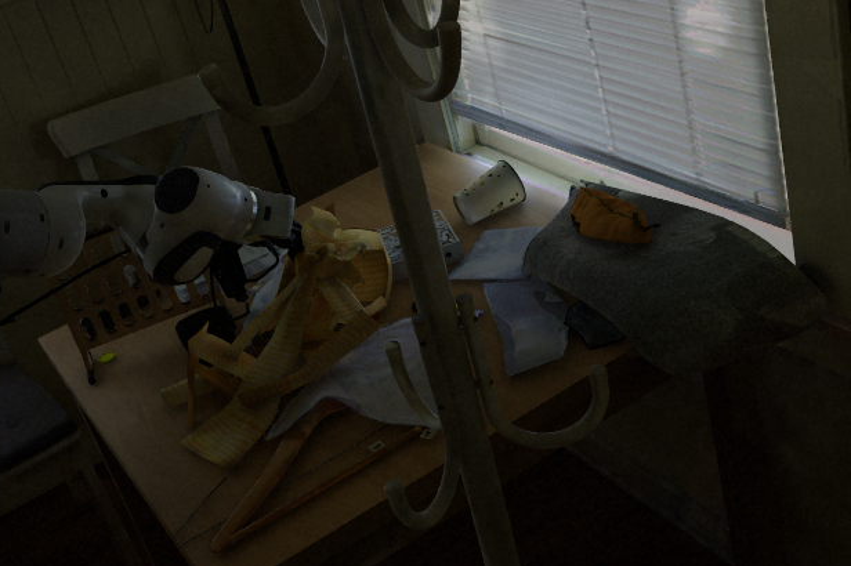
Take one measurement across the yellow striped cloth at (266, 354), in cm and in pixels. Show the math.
Real span ≈ 46.2 cm
Edges: (184, 445), (378, 232)
Span in the image = sqrt((378 - 184)^2 + (445 - 232)^2) = 288 px
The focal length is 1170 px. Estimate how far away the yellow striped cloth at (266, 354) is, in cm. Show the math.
Depth = focal length * real span / span in the image = 1170 * 46.2 / 288 = 187.7 cm
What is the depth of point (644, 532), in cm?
234.3
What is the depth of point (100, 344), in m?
2.01
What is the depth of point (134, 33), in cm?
283.9
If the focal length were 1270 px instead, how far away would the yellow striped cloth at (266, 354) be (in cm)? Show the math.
Depth = focal length * real span / span in the image = 1270 * 46.2 / 288 = 203.7 cm
